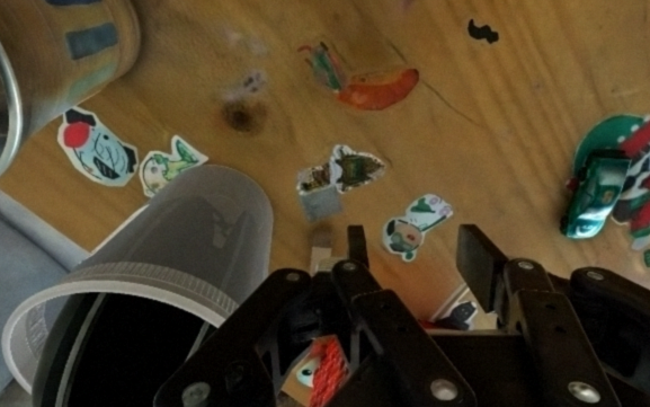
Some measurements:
**Question:** distance from camera to the spot at pixel (646, 267)?
(A) 64.1 cm
(B) 30.8 cm
(C) 14.8 cm
**Answer:** B

**Question:** Quick one: depth of the spot at pixel (223, 70)?
(A) 23.3 cm
(B) 38.6 cm
**Answer:** A

**Question:** The spot at pixel (582, 14) and the spot at pixel (646, 267): distance?
(A) 68.8 cm
(B) 39.5 cm
(C) 22.7 cm
(D) 120.0 cm
**Answer:** C

**Question:** distance from camera to the spot at pixel (437, 279)?
(A) 22.5 cm
(B) 32.1 cm
**Answer:** B

**Question:** The spot at pixel (550, 327) is how far from the camera?
(A) 4.2 cm
(B) 8.4 cm
**Answer:** B

**Question:** what is distance of the spot at pixel (334, 139) to the camera
(A) 25.5 cm
(B) 11.6 cm
**Answer:** A

**Question:** Depth reading at the spot at pixel (582, 14)?
(A) 21.1 cm
(B) 104.7 cm
(C) 36.0 cm
(D) 61.4 cm
**Answer:** A

**Question:** Checking: how far is the spot at pixel (375, 44) from my camera right now?
(A) 22.3 cm
(B) 58.0 cm
(C) 35.9 cm
**Answer:** A

